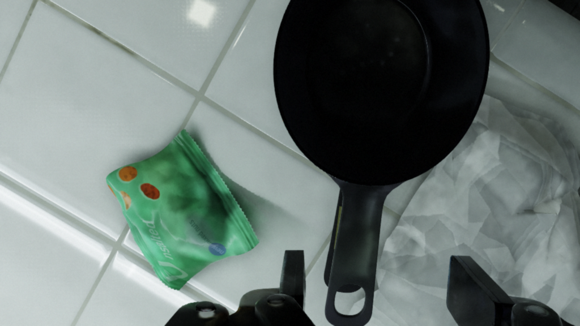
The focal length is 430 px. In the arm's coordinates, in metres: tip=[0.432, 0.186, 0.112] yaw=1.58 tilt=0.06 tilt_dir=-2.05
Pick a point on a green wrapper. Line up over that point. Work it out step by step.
Green wrapper: at (156, 189)
Spot straight below the gripper: (365, 245)
Gap right in the picture ≈ -0.116 m
Gap up in the picture ≈ 0.010 m
Picture right, in the arm's axes = (cos(yaw), sin(yaw)) = (cos(1.58), sin(1.58)) = (-0.009, 1.000)
Picture up, in the arm's axes = (-sin(yaw), cos(yaw)) = (-1.000, -0.009)
Move = gap right × picture right + gap up × picture up = -0.116 × (-0.009, 1.000) + 0.010 × (-1.000, -0.009) = (-0.009, -0.116) m
New position = tip + move = (0.432, 0.186) + (-0.009, -0.116) = (0.423, 0.070) m
Distance to move = √((-0.009)² + (-0.116)²) = 0.116 m
Lined up before moving (within 0.02 m)? 0.116 ≥ 0.02, so no
